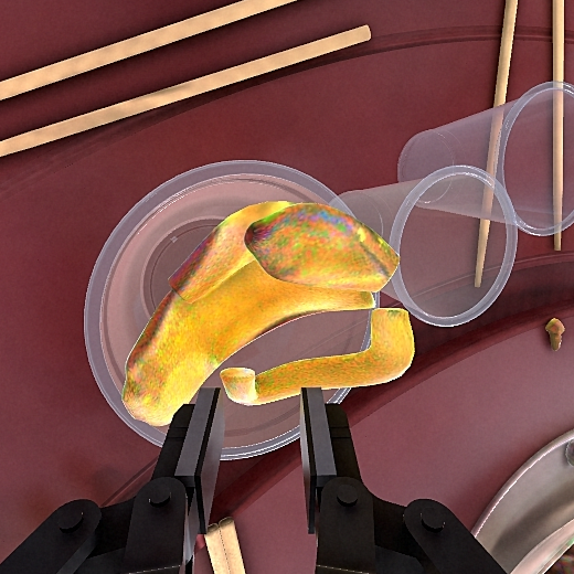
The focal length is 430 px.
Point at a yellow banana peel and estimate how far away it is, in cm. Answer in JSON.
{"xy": [264, 276], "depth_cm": 18.1}
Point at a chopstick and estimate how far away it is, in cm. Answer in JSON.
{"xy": [94, 121], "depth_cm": 18.9}
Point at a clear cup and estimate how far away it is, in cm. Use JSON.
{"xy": [546, 120], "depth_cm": 21.5}
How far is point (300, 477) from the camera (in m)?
0.227
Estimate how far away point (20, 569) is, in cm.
8.6
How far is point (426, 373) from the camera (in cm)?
25.0
